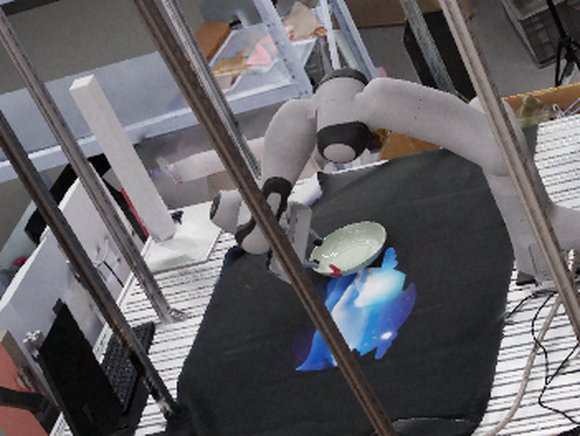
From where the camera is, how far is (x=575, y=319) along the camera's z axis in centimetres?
337.2

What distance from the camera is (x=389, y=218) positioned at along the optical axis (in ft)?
14.294

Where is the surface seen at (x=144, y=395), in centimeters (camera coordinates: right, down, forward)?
(-34.1, 41.7, 415.4)

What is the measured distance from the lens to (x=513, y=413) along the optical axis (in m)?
3.486

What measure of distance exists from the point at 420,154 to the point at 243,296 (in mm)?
613

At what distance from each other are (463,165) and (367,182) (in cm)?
27.4

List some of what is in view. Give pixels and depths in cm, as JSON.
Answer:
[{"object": "monitor", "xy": [83, 372], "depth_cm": 390.0}]

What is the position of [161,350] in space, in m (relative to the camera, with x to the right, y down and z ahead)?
(-0.313, 0.323, 4.295)

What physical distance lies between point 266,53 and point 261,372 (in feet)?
6.985

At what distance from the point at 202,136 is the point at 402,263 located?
6.370 ft

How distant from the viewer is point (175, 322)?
172.10 inches

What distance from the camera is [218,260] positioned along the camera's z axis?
4544mm

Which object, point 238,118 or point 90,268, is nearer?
point 90,268

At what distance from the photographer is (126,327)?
389.3 centimetres

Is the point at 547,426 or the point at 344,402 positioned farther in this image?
the point at 344,402

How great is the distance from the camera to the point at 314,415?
3.804 metres

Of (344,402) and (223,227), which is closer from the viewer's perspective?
(344,402)

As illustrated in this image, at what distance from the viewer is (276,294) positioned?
14.048 feet
